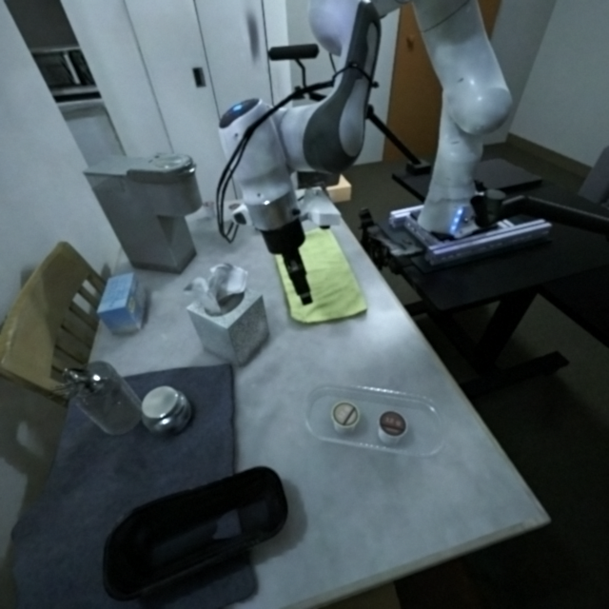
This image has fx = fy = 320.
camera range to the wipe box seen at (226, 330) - 61.8 cm
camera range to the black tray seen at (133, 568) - 43.7 cm
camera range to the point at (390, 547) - 46.8 cm
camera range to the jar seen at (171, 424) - 57.1 cm
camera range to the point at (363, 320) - 78.7 cm
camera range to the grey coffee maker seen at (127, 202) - 80.9 cm
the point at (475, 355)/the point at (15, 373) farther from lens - The point at (475, 355)
